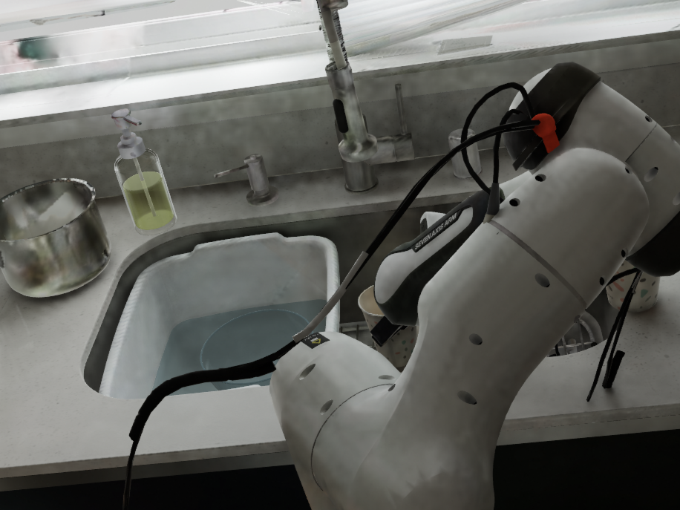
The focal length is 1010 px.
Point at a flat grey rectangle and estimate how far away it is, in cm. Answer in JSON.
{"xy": [448, 44], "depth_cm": 155.1}
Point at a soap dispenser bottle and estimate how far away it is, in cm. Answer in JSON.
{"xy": [144, 177], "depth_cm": 150.4}
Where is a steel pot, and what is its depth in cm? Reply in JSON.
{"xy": [38, 251], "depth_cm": 140.4}
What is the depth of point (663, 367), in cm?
113.3
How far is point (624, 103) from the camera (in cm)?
87.1
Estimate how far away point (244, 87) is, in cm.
154.4
